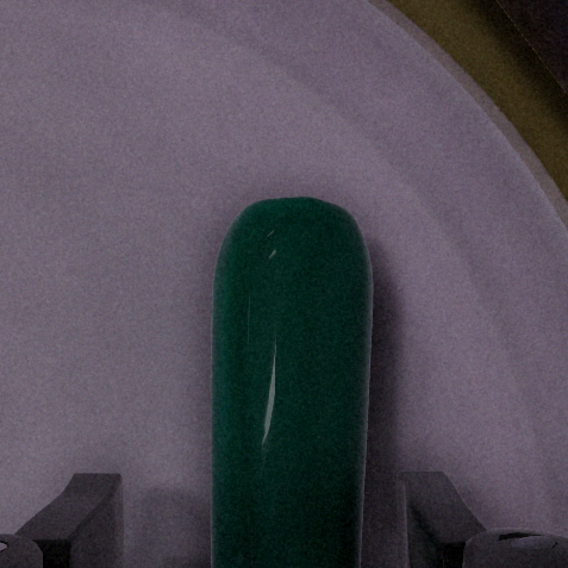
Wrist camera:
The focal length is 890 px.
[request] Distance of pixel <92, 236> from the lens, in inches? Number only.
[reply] 6.4
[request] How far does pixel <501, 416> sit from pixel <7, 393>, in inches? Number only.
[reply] 3.3
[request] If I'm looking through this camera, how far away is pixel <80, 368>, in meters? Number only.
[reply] 0.155
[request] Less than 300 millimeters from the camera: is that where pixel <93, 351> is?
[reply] yep
